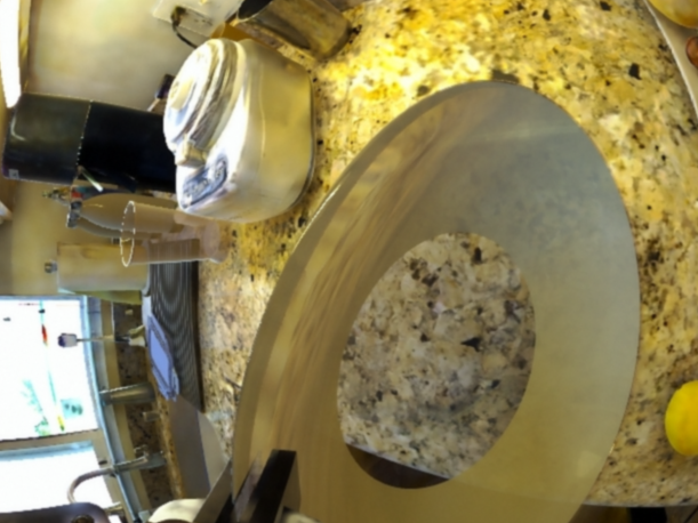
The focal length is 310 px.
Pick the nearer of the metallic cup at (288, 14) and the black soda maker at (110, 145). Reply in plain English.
The nearer one is the metallic cup.
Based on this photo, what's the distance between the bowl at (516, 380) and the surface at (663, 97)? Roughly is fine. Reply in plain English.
The distance is about 30 cm.
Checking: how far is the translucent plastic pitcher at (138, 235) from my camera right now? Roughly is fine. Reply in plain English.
39 cm.
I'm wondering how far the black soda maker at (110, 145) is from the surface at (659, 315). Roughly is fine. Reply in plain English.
They're about 75 cm apart.
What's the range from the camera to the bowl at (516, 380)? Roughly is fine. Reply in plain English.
It's roughly 22 cm from the lens.
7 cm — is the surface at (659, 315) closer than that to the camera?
no
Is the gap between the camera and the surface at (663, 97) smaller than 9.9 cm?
no
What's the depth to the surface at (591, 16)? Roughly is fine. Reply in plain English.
Approximately 18 cm.
